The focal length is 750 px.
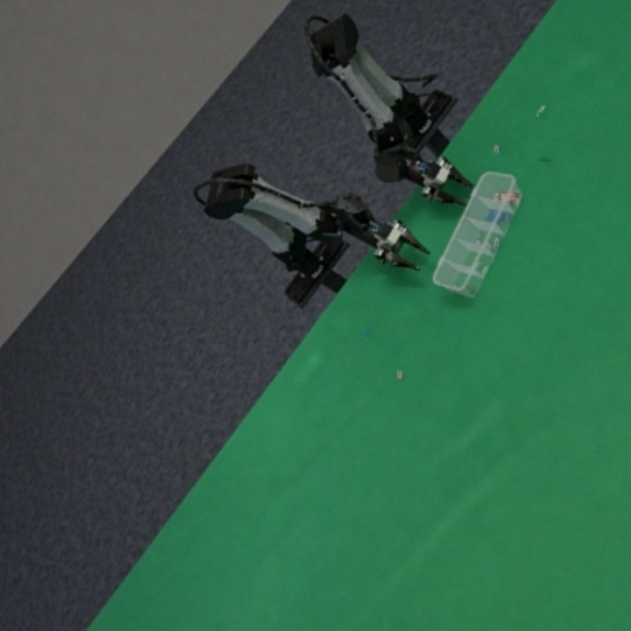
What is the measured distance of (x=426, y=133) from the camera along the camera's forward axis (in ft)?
6.189

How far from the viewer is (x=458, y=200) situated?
5.519 feet

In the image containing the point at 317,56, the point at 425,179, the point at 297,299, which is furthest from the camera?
the point at 297,299

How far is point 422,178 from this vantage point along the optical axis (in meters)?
1.698

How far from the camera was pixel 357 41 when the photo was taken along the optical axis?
1623 millimetres

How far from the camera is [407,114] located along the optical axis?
1803 mm

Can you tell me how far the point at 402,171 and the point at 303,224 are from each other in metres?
0.252

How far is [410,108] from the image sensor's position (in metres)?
1.795

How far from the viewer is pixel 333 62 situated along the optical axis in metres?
1.632

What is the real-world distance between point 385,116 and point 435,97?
0.909 feet

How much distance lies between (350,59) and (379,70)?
5.75 inches

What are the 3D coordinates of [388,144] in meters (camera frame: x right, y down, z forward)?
(0.169, -0.397, 1.717)

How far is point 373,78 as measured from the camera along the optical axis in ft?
5.619

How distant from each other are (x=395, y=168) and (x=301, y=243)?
0.324 meters

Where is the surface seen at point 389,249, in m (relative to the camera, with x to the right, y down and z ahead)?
(0.166, -0.148, 1.660)

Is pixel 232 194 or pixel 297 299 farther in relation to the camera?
pixel 297 299
